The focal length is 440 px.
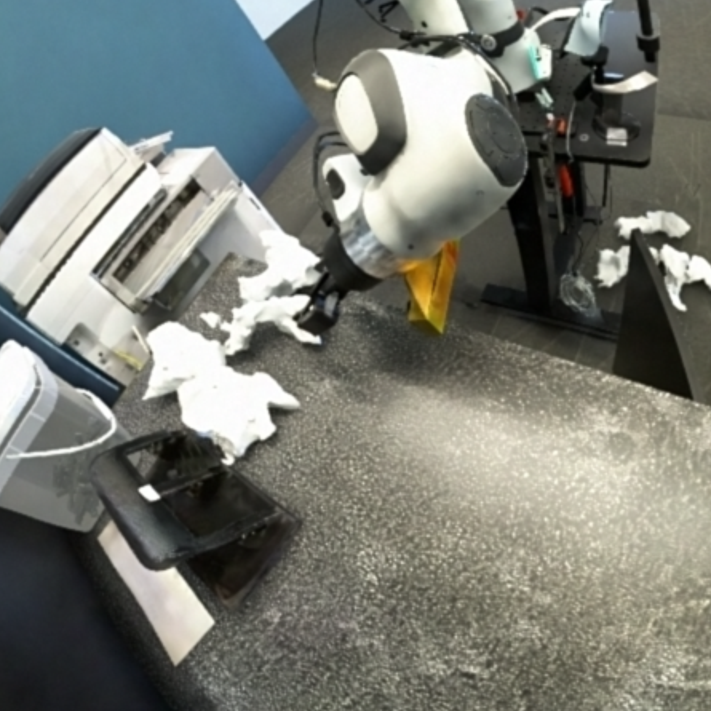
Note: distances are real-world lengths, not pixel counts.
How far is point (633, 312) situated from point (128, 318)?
1211 mm

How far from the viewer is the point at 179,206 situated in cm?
110.2

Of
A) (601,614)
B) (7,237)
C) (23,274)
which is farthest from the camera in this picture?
(23,274)

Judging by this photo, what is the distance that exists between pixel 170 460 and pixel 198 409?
11.2 centimetres

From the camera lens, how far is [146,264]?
103.1 centimetres

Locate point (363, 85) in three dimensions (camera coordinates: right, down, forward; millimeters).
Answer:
(12, -204, 291)

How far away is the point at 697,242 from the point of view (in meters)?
1.230

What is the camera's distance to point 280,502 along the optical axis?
0.532 meters

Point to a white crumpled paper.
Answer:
(248,320)

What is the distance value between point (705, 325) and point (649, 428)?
1.110m

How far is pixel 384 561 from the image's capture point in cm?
44.8

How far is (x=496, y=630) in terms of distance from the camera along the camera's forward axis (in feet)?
1.202

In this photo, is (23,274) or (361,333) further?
(23,274)

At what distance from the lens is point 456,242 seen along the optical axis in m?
0.476

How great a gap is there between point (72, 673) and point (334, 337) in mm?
577

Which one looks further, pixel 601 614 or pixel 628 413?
pixel 628 413

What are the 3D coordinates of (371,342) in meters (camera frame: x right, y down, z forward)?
(0.022, -0.017, 0.596)

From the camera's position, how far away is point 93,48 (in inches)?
56.99
